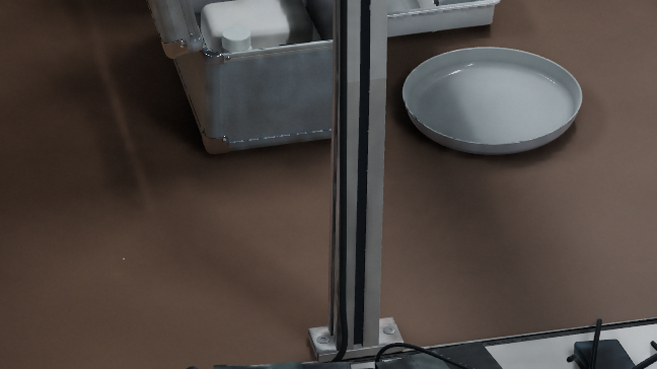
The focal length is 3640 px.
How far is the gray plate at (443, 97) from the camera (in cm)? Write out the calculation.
Actual size ≈ 18.2 cm
Opposite edges: (403, 100), (581, 100)
Size in the image = 581 - 403 = 178 px
Distance = focal length * actual size / size in the image = 3640 * 18.2 / 178 = 372.2 cm
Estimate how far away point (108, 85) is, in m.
3.747
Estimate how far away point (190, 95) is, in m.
3.699
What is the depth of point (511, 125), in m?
3.692
